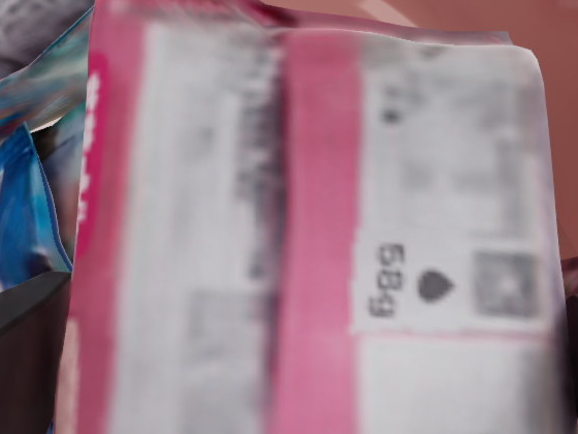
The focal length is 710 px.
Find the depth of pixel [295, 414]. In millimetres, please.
Approx. 96 millimetres.

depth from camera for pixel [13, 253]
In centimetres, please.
Approx. 17 centimetres.

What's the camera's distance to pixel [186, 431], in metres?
Approx. 0.09 metres.

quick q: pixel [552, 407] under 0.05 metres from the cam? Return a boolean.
False

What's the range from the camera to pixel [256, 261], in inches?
Approx. 4 inches.

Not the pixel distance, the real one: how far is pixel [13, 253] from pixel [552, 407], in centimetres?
Approx. 12 centimetres.

